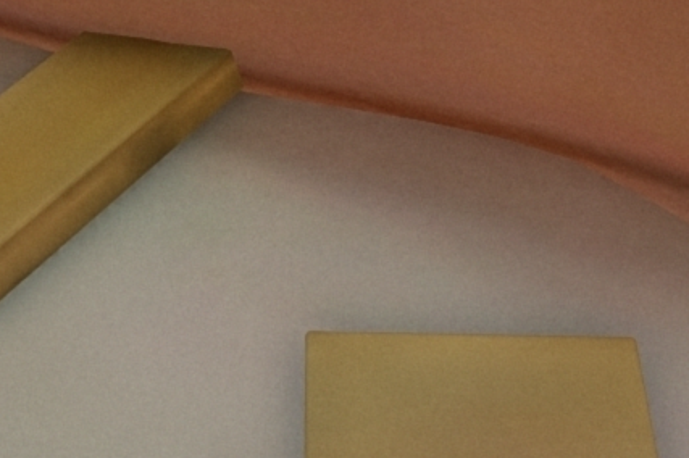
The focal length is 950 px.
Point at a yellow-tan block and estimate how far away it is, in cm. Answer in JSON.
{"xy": [494, 400], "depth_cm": 15.9}
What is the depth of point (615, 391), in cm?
16.0
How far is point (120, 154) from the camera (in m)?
0.189
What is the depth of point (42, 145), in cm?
18.6
